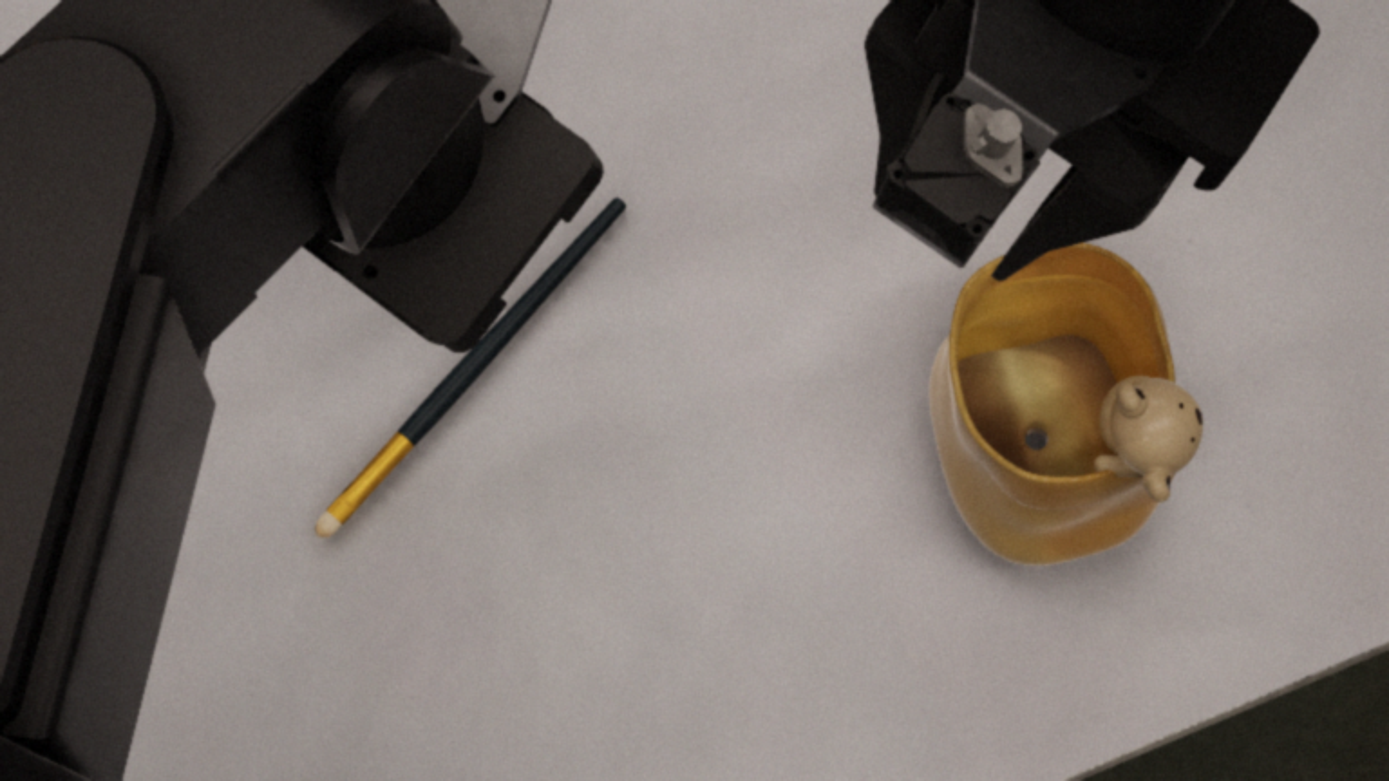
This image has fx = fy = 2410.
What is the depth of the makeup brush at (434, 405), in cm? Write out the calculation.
Physical size ≈ 15.0 cm
Edges: (316, 536), (622, 200)
Size in the image = √((622 - 316)² + (536 - 200)²) = 454 px
Distance = focal length × physical size / size in the image = 2410 × 15.0 / 454 = 79.6 cm
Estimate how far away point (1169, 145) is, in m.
0.591
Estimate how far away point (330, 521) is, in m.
0.775
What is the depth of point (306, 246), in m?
0.643
